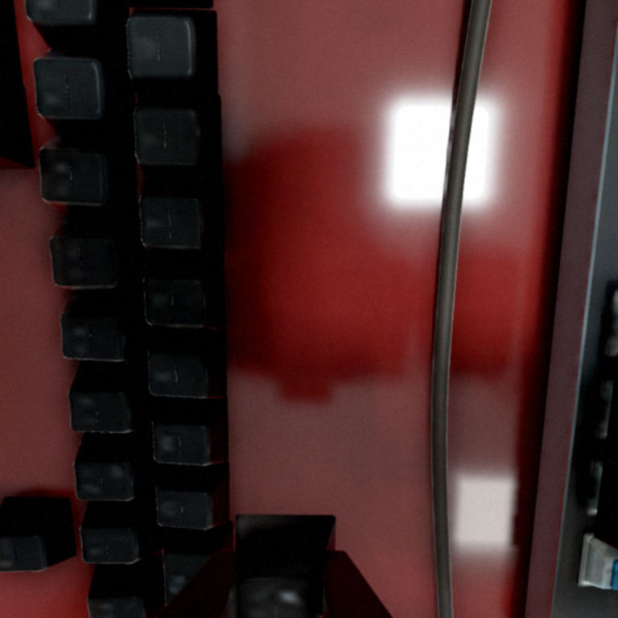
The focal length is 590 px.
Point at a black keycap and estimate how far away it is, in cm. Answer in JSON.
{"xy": [71, 166], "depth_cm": 12.6}
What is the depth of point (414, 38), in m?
0.127
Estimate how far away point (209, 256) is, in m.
0.141
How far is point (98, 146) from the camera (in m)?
0.128
